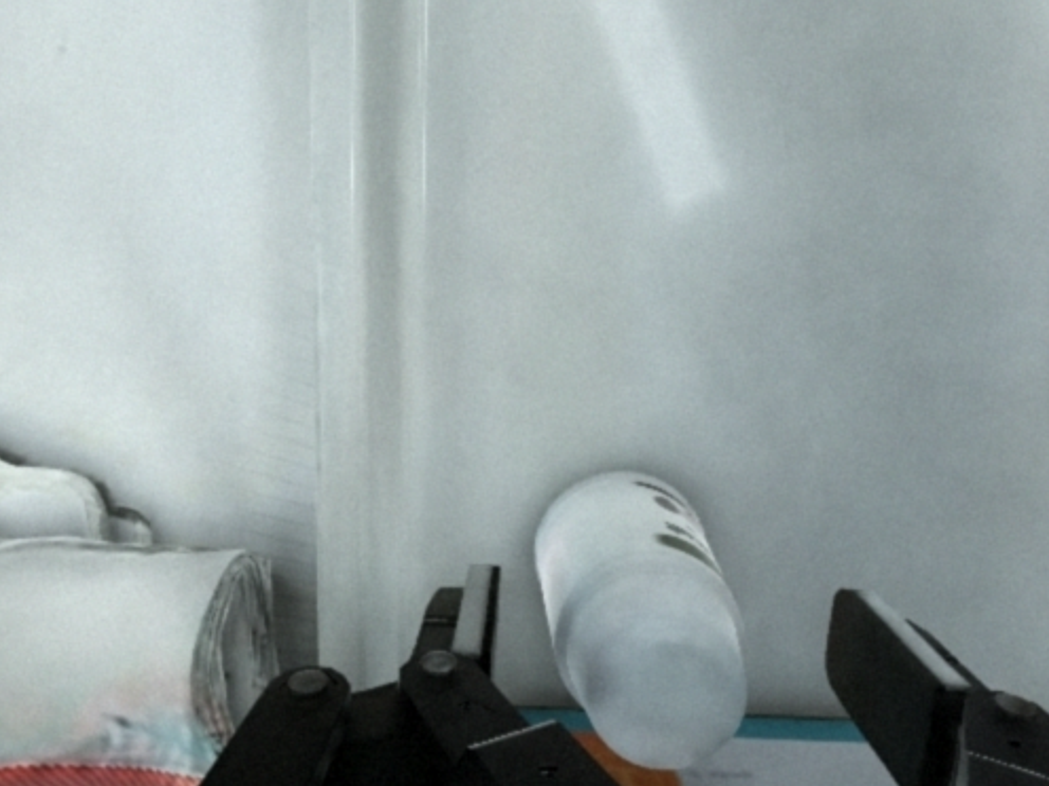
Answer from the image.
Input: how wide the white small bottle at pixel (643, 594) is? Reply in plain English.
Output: It's about 1.5 in across.
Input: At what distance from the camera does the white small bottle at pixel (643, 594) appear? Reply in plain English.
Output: It's about 5.6 in away.
